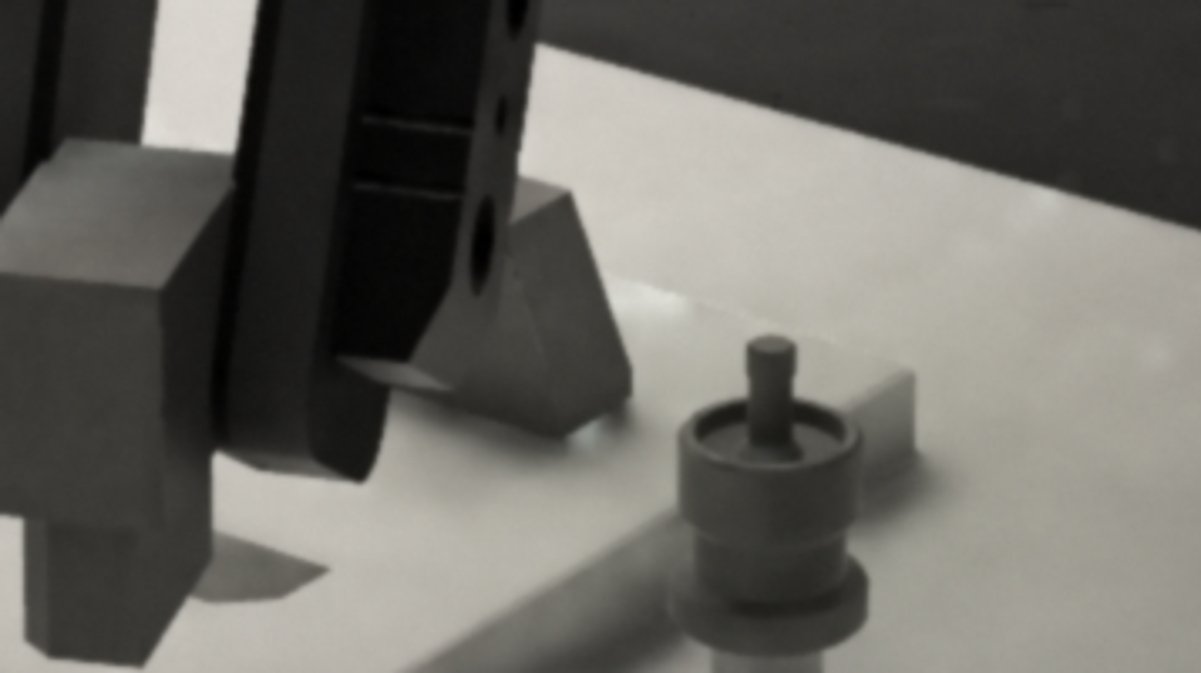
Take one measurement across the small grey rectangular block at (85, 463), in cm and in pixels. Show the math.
Real size ≈ 3.2 cm
Endpoints: (73, 658), (106, 141)
Size in the image = √((106 − 73)² + (658 − 141)²) = 518 px
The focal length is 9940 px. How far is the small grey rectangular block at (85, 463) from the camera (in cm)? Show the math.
Depth = focal length × real size ÷ size in the image = 9940 × 3.2 ÷ 518 = 61.4 cm
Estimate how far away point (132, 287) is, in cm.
58.9
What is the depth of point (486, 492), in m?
0.77
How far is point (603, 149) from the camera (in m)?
0.85
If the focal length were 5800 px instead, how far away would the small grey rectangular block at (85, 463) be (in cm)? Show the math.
Depth = focal length × real size ÷ size in the image = 5800 × 3.2 ÷ 518 = 35.8 cm
